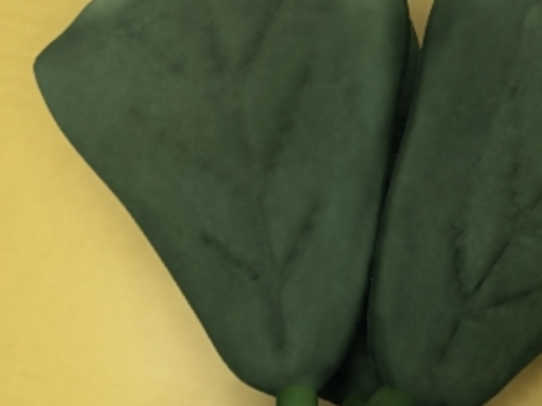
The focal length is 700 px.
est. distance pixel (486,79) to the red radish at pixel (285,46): 3.2 cm
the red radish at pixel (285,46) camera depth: 11.6 cm
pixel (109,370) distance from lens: 16.1 cm
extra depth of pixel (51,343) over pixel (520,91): 5.5 cm
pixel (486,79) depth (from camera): 10.8 cm
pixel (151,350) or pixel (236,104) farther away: pixel (151,350)
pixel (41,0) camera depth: 16.2 cm
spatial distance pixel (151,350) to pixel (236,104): 6.7 cm
